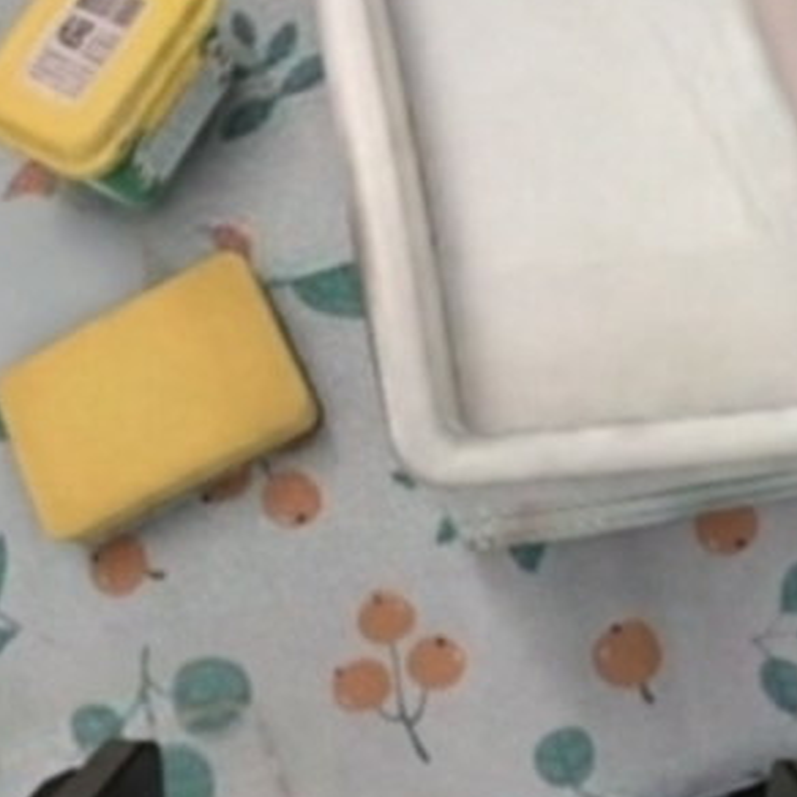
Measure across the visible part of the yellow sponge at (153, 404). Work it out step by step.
Actual size ≈ 7.6 cm
Endpoints: (106, 314), (198, 491)
Size in pixels = √((198 − 106)² + (491 − 314)²) = 199 px
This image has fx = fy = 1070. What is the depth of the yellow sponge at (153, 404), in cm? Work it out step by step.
Depth = focal length × actual size / size in pixels = 1070 × 7.6 / 199 = 40.9 cm
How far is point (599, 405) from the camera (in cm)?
20.0
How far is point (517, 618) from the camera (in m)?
0.394
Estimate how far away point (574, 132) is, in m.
0.204
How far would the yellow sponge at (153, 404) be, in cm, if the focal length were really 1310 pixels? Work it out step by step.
Depth = focal length × actual size / size in pixels = 1310 × 7.6 / 199 = 50.0 cm
